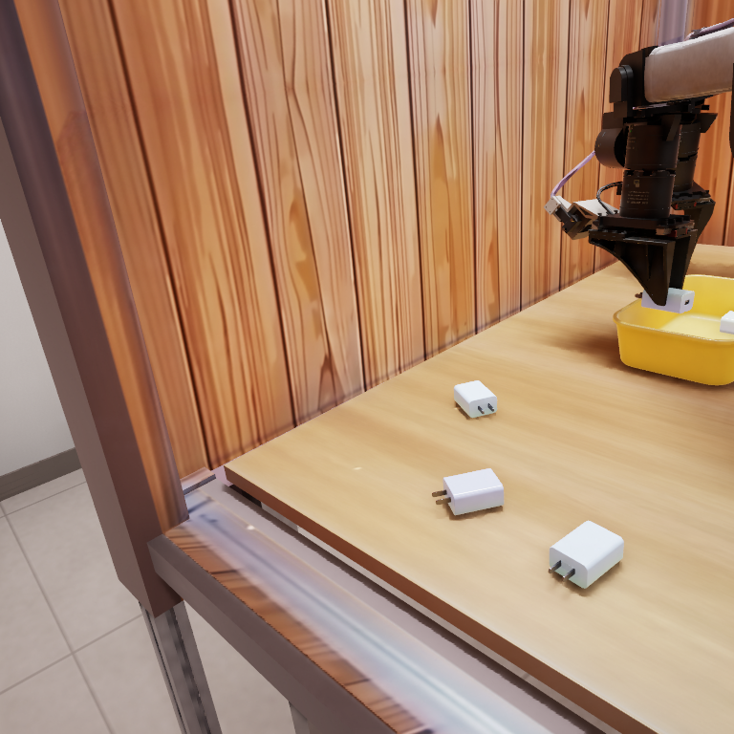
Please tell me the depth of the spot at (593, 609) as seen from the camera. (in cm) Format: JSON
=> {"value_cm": 47.7}
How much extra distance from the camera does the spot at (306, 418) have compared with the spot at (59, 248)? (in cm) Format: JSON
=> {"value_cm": 33.3}
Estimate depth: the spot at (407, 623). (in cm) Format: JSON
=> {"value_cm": 51.9}
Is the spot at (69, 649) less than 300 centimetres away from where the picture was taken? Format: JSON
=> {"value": true}
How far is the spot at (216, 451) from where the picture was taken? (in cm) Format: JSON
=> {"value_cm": 77.2}
